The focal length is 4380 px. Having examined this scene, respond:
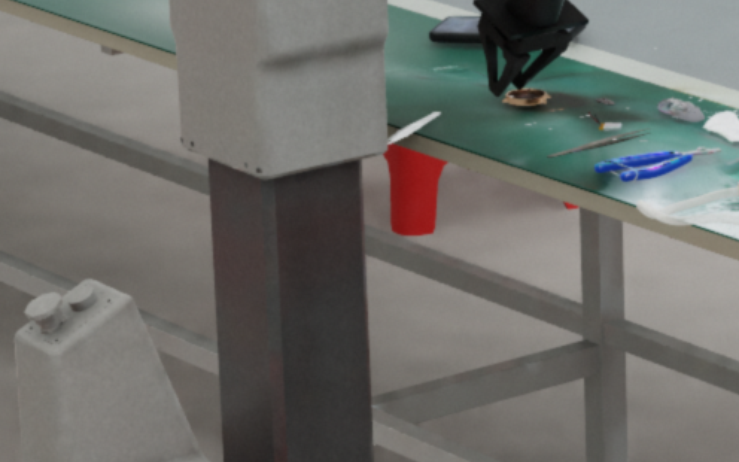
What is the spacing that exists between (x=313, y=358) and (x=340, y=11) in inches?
14.64

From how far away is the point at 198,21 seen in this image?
445.7cm

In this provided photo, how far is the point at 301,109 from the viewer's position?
14.492ft

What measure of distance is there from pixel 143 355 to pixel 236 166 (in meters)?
0.214

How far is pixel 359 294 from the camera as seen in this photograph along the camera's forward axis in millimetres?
4535

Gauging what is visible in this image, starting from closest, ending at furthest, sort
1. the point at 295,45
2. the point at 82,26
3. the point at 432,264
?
the point at 295,45 → the point at 82,26 → the point at 432,264

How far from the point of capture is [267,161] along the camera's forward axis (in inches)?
173.58

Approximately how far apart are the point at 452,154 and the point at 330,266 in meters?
0.170

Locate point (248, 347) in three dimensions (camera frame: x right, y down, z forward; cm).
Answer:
(-12.6, 12.1, 453.4)

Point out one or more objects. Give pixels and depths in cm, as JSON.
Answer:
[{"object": "blue side cutters", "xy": [680, 160], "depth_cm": 437.0}, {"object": "black smartphone", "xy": [449, 32], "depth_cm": 489.6}]

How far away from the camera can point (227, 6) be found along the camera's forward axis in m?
4.403

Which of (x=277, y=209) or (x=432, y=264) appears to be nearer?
(x=277, y=209)

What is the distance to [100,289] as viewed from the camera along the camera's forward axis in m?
4.433

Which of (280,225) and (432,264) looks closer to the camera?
(280,225)

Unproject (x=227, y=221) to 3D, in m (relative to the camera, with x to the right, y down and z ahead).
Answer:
(-0.147, -0.010, 4.521)

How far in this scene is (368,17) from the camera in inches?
174.25

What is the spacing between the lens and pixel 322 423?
14.911 feet

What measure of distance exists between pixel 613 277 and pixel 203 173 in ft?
3.105
